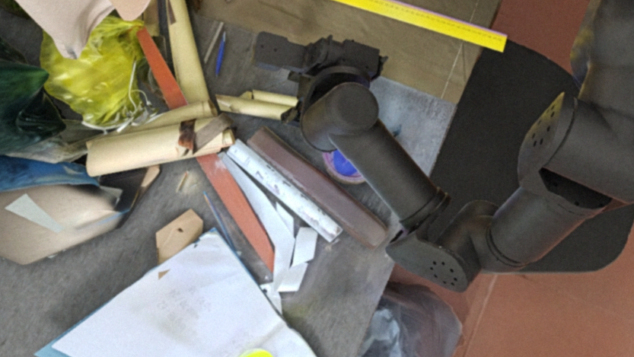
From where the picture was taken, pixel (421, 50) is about 5.2 ft away.
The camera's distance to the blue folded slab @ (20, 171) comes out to 4.8 ft.
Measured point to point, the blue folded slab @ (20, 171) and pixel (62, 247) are 0.5 ft apart.
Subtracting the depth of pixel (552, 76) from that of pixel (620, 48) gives -3.9 ft.
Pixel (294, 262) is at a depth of 5.0 ft.
